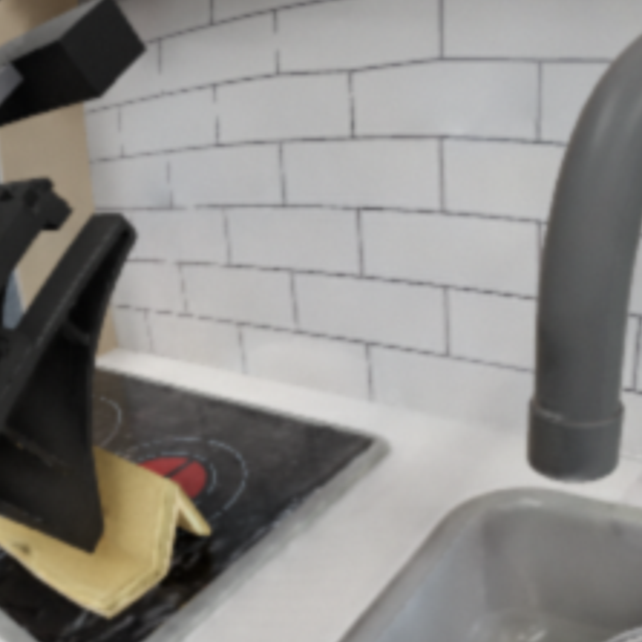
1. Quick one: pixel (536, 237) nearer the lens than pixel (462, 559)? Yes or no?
No.
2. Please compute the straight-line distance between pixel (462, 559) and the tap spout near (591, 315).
14.5 centimeters.
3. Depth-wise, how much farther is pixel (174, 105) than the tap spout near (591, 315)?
26.4 centimeters.
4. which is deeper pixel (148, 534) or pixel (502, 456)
Pixel (502, 456).
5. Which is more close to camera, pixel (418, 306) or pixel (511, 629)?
Pixel (511, 629).
